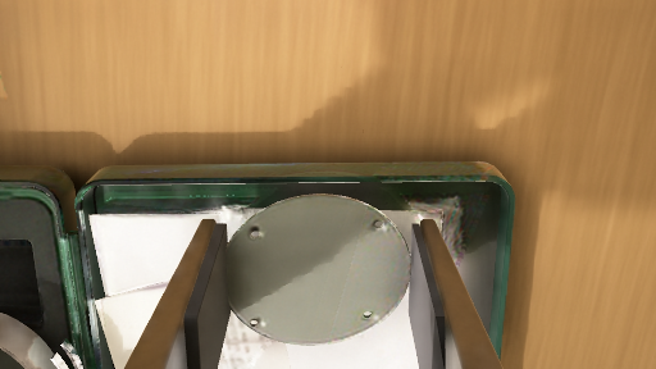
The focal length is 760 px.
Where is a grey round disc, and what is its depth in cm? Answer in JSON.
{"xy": [313, 265], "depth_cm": 21.0}
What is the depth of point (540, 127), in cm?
23.4
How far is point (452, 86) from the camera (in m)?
0.23
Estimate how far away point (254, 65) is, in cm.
22.7
